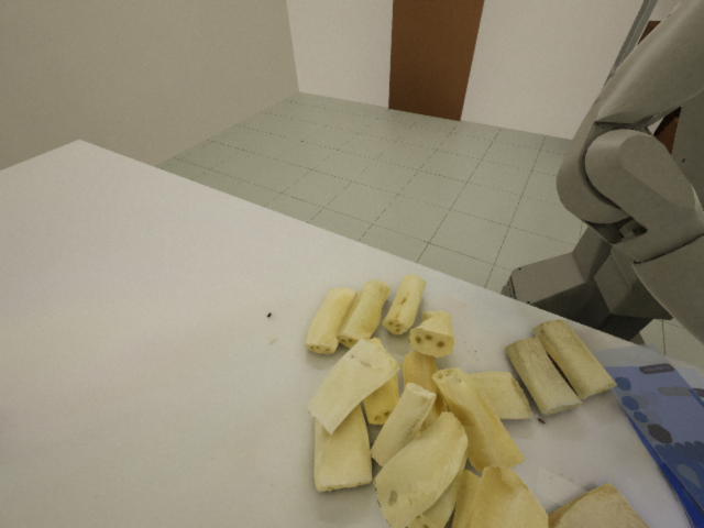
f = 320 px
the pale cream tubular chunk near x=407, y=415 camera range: 44.0 cm.
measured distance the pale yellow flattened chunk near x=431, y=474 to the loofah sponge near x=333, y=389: 16.9 cm.
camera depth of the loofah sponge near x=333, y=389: 48.5 cm.
